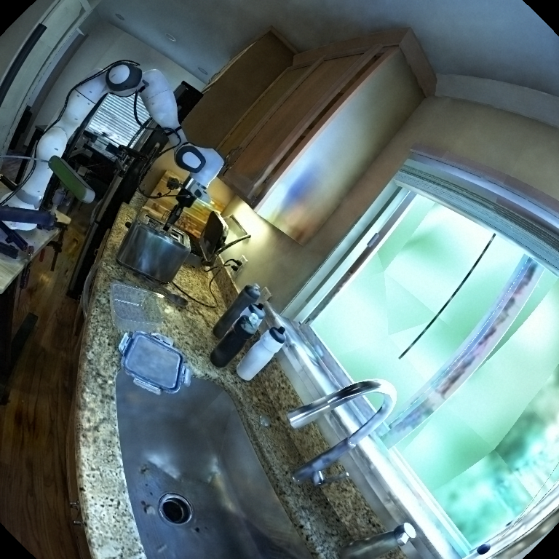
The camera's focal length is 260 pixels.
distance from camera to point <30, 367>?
About 893 mm
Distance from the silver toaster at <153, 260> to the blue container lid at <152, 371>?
About 465 mm
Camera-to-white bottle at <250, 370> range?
About 824 mm
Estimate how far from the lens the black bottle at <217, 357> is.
About 789 mm
